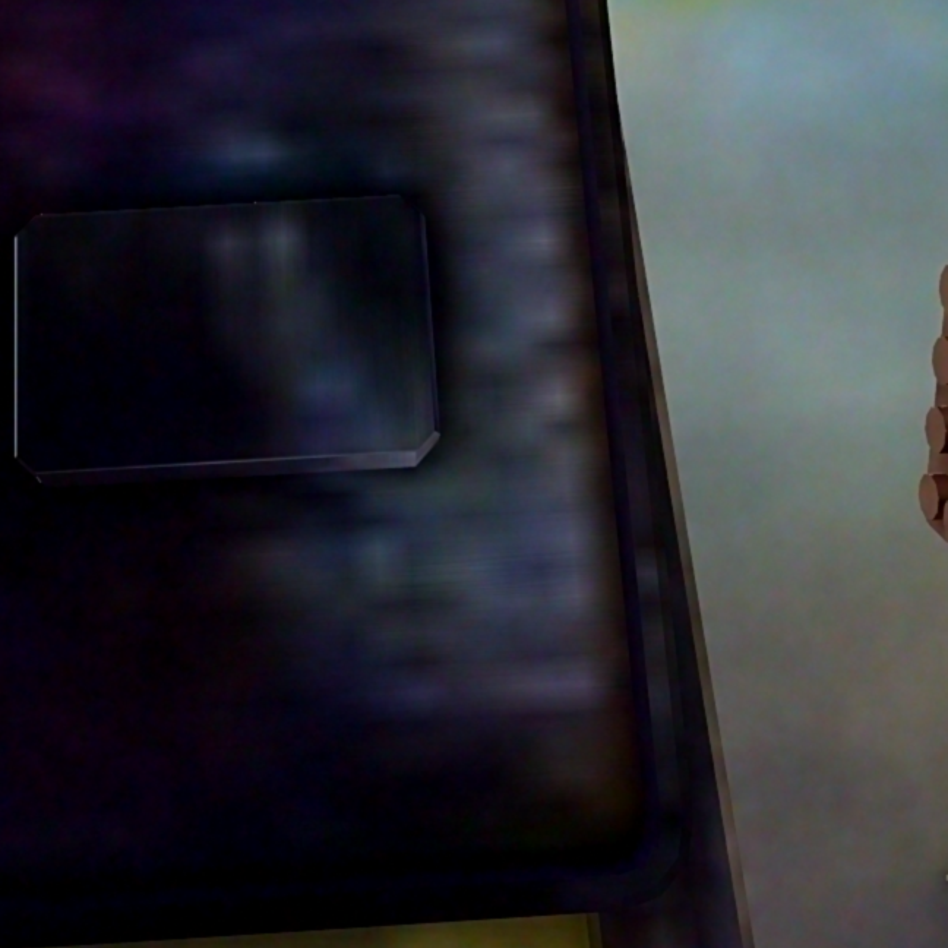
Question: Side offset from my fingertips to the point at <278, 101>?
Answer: Best guess: 0.6 centimetres to the left.

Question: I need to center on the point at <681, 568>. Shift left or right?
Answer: Right, I think.

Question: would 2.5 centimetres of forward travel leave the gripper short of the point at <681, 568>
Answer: Yes

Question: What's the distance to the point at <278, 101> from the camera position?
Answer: About 11.4 centimetres.

